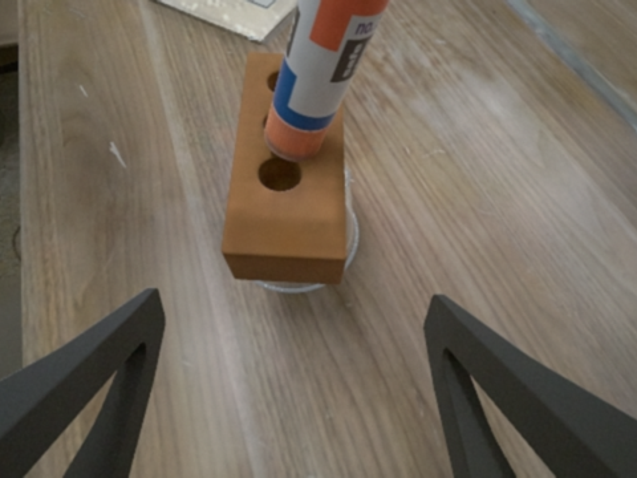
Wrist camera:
nearer of the orange glue stick at column 329, row 73 and the spot at pixel column 420, row 398: orange glue stick at column 329, row 73
camera range to the spot at pixel column 498, row 156 (inches): 11.8
depth reading for the spot at pixel column 443, row 345 (inches): 4.0
farther of the spot at pixel column 118, row 425 and the spot at pixel column 348, row 404: spot at pixel column 348, row 404
the spot at pixel column 308, row 161 distance from lens (inches): 6.8
range to the spot at pixel column 473, row 318 (inches): 3.7
direct distance the spot at pixel column 348, row 404–the orange glue stick at column 329, row 73 (inches): 6.6
